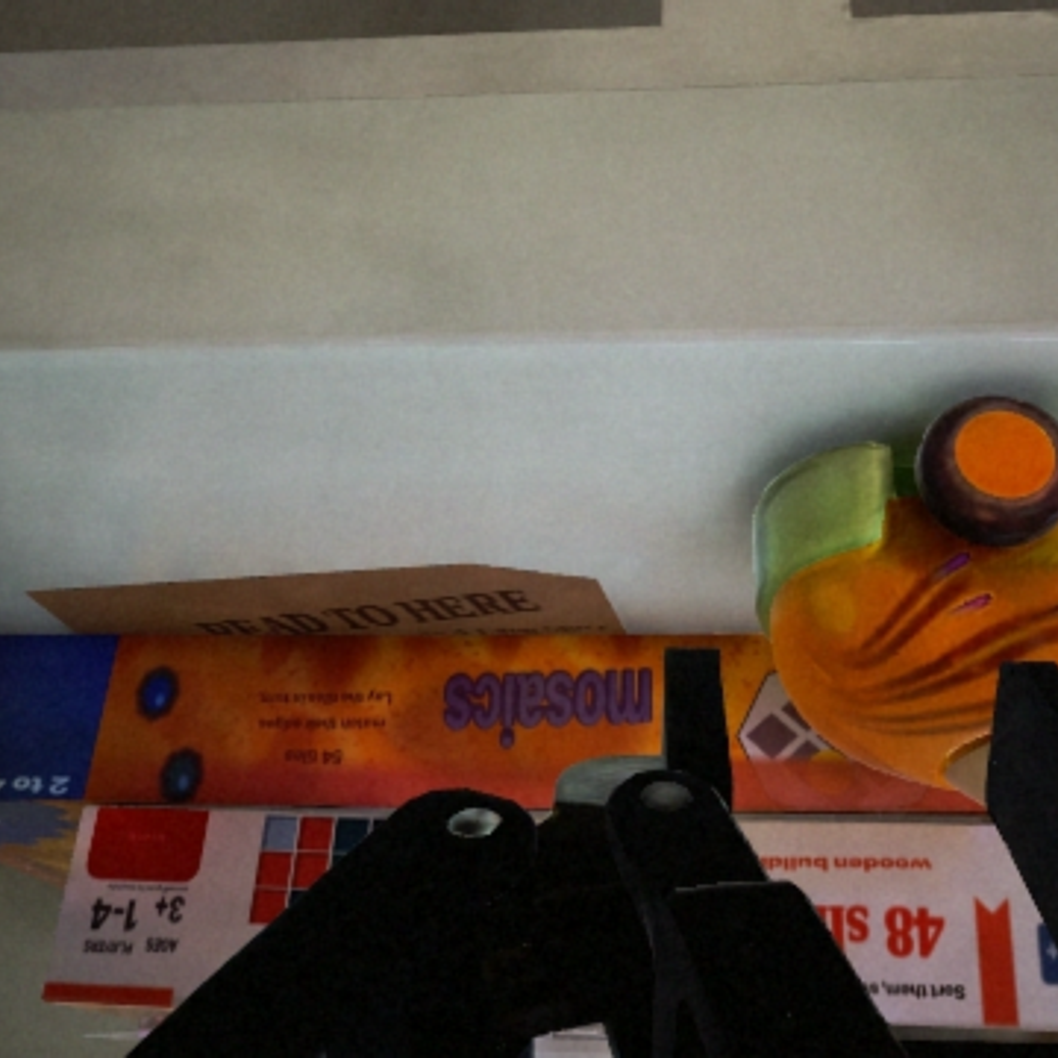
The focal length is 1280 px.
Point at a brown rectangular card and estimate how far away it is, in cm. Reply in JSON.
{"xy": [492, 595], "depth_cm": 34.1}
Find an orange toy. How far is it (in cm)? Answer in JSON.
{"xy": [897, 601], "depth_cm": 23.8}
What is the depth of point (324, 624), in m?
0.365
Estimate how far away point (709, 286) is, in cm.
23.7
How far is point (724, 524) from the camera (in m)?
0.300
